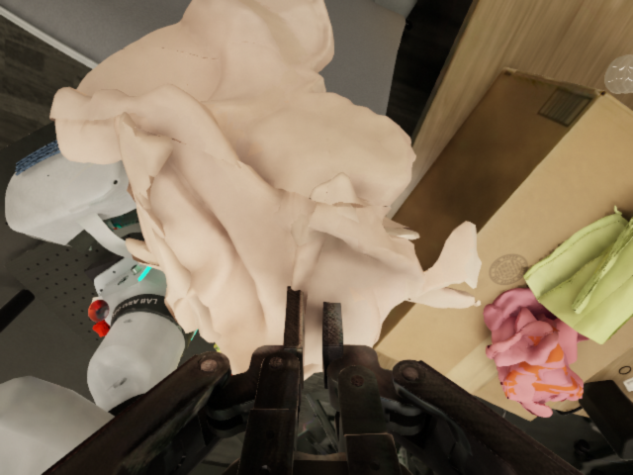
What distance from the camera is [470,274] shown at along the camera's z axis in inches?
7.43

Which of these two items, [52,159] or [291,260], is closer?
[291,260]

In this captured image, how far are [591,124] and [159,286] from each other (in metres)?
0.62

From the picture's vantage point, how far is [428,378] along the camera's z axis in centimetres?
11.3

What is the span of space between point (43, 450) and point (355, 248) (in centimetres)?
40.7

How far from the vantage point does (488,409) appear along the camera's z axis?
0.10 metres

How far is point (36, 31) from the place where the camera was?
330 millimetres

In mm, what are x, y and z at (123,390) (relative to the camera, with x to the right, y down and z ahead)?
(-245, 194, 487)

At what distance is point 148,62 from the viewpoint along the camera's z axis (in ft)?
0.69

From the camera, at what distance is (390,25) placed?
1.698 ft

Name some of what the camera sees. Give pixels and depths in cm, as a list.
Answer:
- pink shirt (544, 373): 53.1 cm
- yellow-green cloth (592, 280): 48.4 cm

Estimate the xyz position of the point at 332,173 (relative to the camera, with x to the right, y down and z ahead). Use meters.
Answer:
(0.005, -0.021, 0.128)

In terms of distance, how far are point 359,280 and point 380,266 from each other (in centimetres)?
1.1

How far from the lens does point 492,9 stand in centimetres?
60.9

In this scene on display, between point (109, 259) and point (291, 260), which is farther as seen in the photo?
point (109, 259)

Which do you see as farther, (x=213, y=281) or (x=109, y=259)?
(x=109, y=259)

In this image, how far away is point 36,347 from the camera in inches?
34.54

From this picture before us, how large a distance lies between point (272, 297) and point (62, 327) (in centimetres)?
88.3
